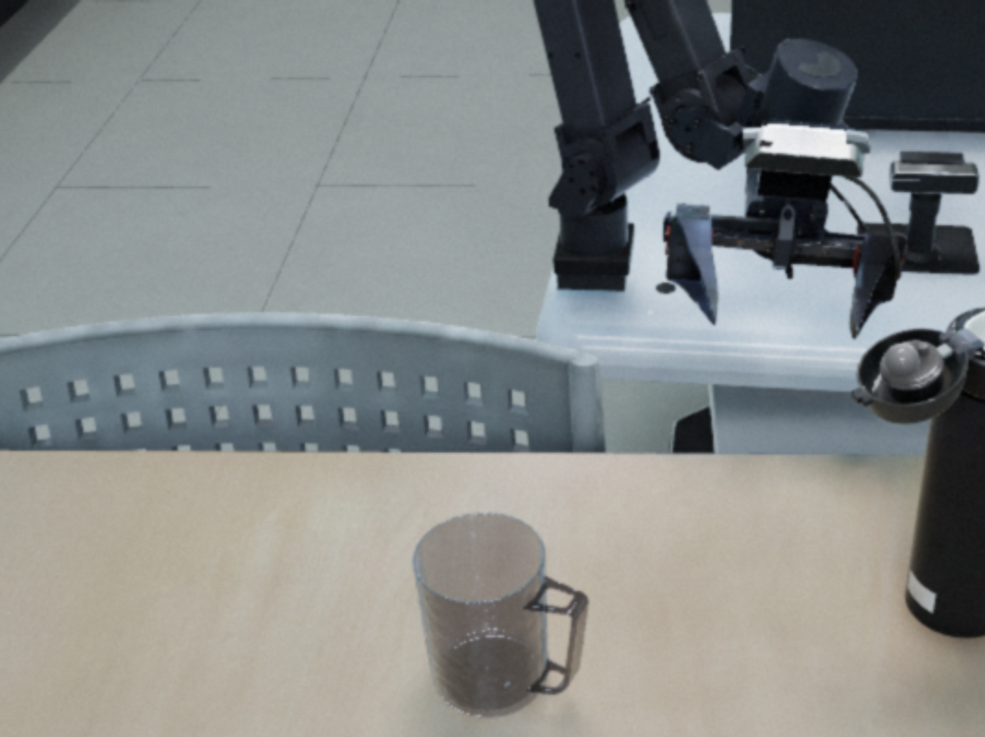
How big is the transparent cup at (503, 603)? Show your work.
Actual span ≈ 12.0 cm
Opposite edges: (487, 511), (522, 709)
Apparent span = √((522 - 487)² + (709 - 511)²) = 201 px
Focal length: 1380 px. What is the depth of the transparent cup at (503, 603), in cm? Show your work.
Depth = focal length · actual span / apparent span = 1380 · 12.0 / 201 = 82.4 cm
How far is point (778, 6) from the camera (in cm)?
142.2
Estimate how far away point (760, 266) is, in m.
1.308
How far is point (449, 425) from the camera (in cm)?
108.7
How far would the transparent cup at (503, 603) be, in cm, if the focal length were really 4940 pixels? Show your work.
Depth = focal length · actual span / apparent span = 4940 · 12.0 / 201 = 294.9 cm
